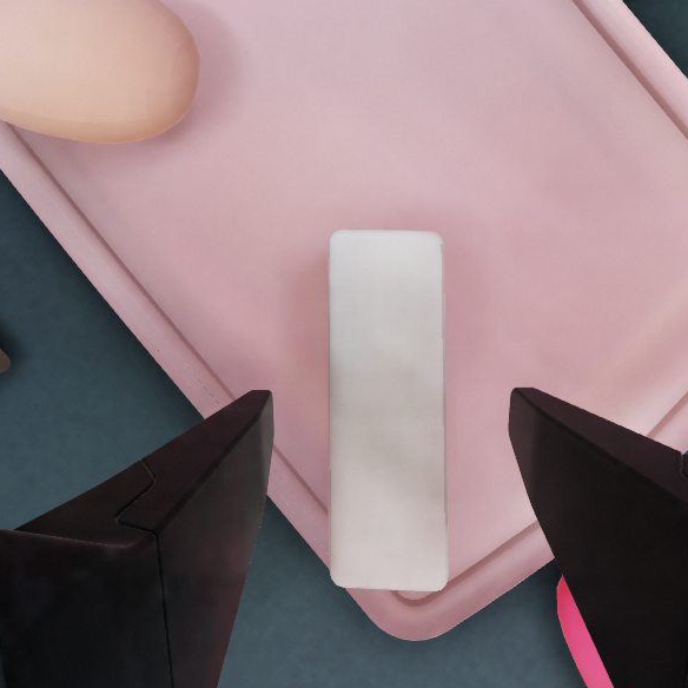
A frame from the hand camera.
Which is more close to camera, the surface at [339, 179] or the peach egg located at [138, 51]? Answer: peach egg located at [138, 51]
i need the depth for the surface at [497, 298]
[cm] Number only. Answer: 14.0
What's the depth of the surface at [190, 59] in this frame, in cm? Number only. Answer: 11.3
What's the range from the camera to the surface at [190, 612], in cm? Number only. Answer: 6.8
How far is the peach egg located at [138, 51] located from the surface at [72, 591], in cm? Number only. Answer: 10.2
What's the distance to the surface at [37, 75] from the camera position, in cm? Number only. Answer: 10.5
